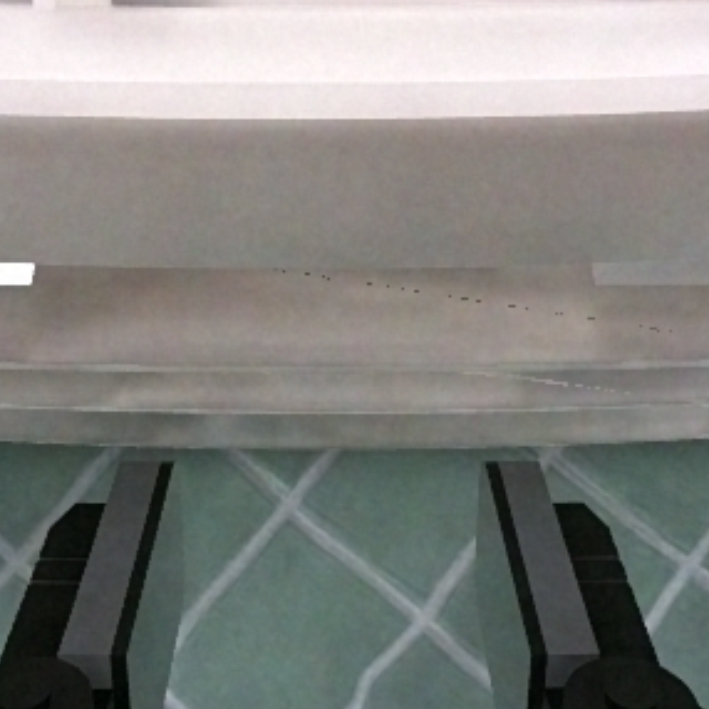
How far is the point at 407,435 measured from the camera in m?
0.284

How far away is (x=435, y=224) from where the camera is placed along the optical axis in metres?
0.099

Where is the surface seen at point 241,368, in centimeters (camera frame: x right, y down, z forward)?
(-1.5, 0.2, 16.4)

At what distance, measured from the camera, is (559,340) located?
16.2cm

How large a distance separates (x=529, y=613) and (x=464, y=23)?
0.067 meters

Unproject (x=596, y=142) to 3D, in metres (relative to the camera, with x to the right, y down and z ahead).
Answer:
(0.017, -0.015, 0.087)

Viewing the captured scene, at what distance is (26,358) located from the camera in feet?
0.529

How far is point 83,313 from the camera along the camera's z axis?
0.162 meters

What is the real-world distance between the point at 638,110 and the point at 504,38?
0.010 meters

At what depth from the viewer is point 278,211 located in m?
0.096

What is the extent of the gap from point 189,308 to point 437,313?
0.032m

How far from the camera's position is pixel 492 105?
8.3 centimetres

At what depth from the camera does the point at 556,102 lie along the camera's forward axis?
8.3 cm

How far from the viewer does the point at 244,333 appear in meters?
0.162

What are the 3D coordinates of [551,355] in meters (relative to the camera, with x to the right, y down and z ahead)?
(0.025, 0.000, 0.162)
